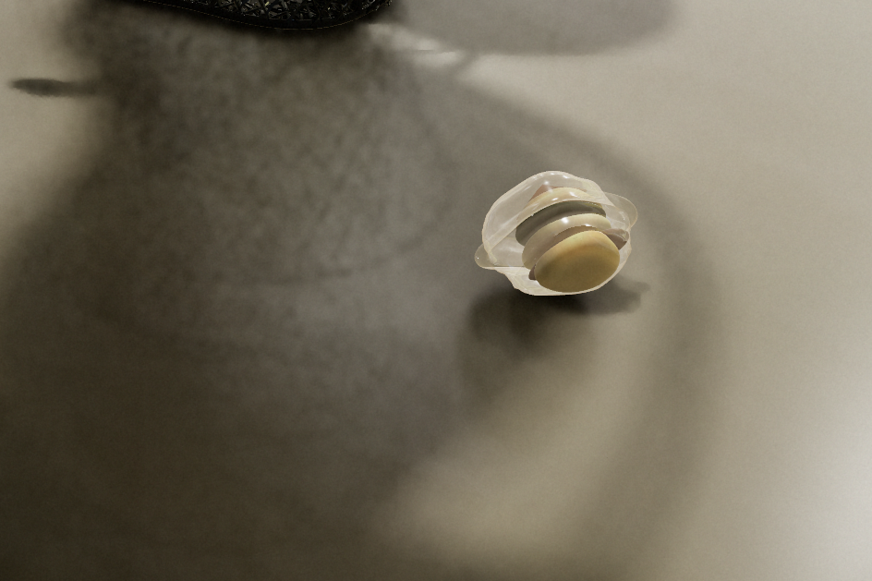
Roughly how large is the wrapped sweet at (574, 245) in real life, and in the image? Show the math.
Physical size ≈ 4.2 cm
Opposite edges: (494, 203), (620, 269)
Size in the image = sqrt((620 - 494)^2 + (269 - 203)^2) = 142 px
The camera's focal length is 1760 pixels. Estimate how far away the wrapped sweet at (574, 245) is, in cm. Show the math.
Depth = focal length * physical size / size in the image = 1760 * 4.2 / 142 = 52.1 cm
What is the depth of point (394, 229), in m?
0.540
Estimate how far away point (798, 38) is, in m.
0.747
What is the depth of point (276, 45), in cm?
64.6
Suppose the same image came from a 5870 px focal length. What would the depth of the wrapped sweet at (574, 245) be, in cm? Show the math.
Depth = focal length * physical size / size in the image = 5870 * 4.2 / 142 = 173.6 cm
